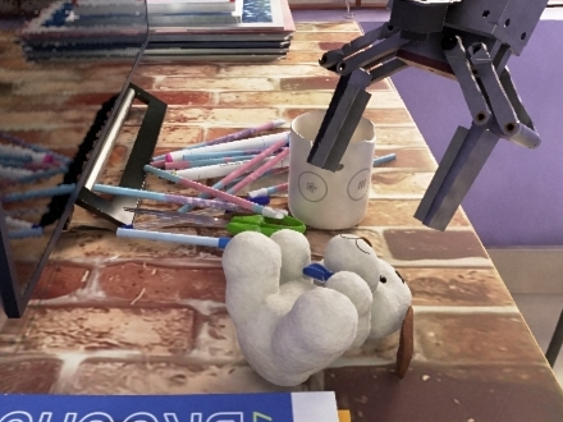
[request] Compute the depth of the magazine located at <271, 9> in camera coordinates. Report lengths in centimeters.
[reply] 109.4 cm
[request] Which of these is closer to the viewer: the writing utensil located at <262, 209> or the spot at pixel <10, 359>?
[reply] the spot at pixel <10, 359>
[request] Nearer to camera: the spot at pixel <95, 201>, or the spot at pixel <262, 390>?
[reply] the spot at pixel <262, 390>
